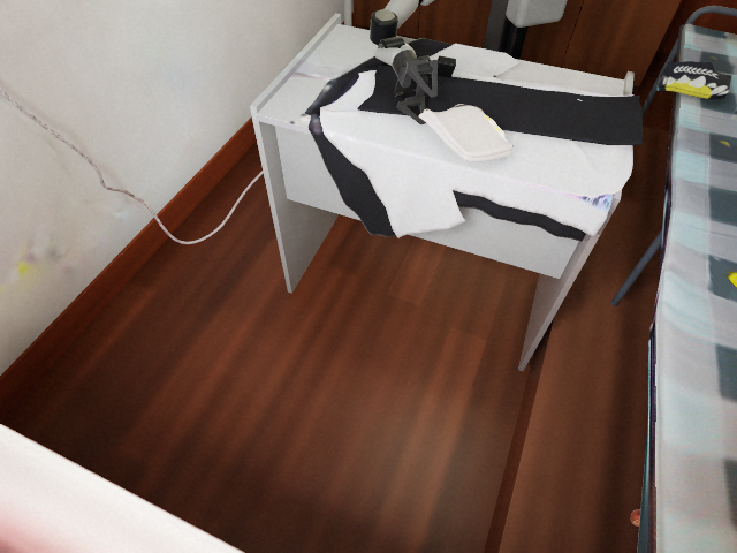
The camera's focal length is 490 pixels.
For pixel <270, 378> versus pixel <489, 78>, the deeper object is pixel <270, 378>.
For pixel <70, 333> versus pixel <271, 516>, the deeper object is pixel <70, 333>.
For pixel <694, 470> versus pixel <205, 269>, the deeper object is pixel <205, 269>.
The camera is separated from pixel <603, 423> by 4.1 ft.
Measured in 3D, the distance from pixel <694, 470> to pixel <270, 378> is 3.7 ft.
